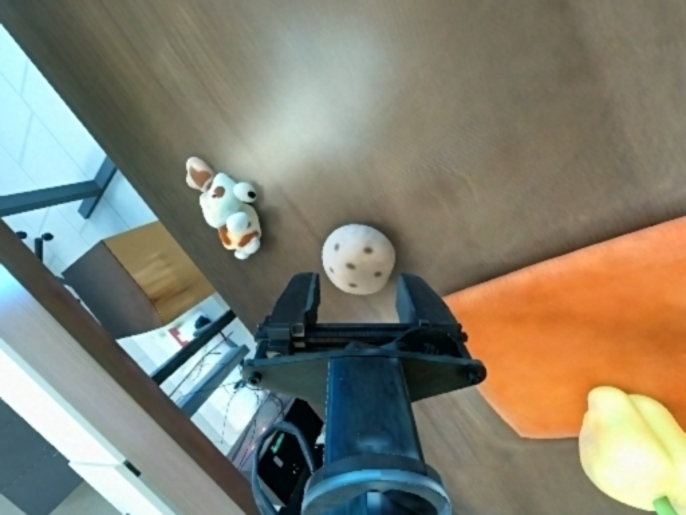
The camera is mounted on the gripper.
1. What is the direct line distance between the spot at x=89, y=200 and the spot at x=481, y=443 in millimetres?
2042
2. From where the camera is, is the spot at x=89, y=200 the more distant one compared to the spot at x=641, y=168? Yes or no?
yes
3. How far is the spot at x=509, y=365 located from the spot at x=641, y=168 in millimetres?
143
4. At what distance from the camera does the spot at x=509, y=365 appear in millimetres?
201
